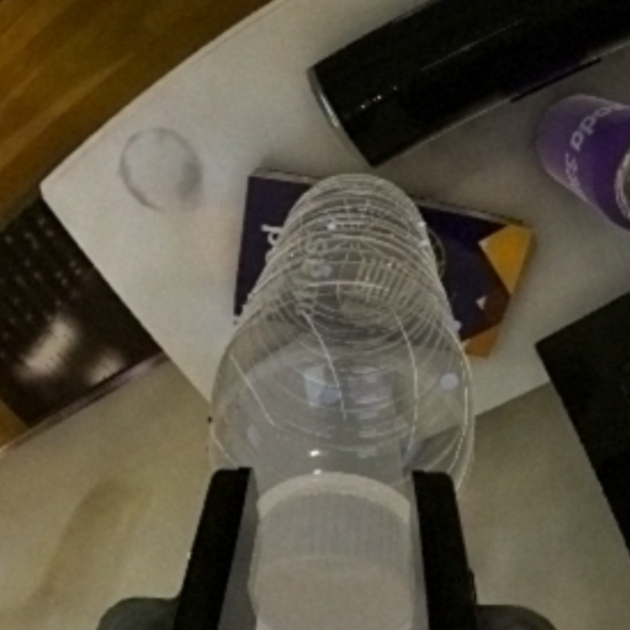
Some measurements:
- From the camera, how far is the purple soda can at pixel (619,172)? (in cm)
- 22.1 cm.
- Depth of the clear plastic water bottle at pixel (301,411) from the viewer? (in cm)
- 9.4 cm.
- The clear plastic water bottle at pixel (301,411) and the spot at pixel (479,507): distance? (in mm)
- 392 mm.
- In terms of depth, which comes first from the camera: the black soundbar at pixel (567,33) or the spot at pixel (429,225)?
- The black soundbar at pixel (567,33).
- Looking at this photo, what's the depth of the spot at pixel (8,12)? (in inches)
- 34.6 in.
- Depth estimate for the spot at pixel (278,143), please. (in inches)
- 13.8 in.
